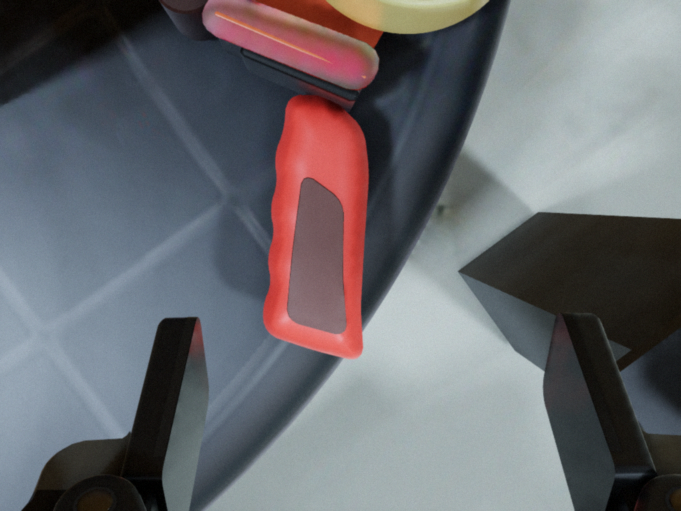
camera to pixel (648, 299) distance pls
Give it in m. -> Roughly 0.548 m
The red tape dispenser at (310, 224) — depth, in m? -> Roughly 0.306 m
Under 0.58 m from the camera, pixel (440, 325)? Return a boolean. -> False
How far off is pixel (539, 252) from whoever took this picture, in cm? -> Roughly 85.5 cm
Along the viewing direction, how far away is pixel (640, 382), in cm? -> Roughly 34.9 cm
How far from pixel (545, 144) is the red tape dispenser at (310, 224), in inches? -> Roughly 31.9 in
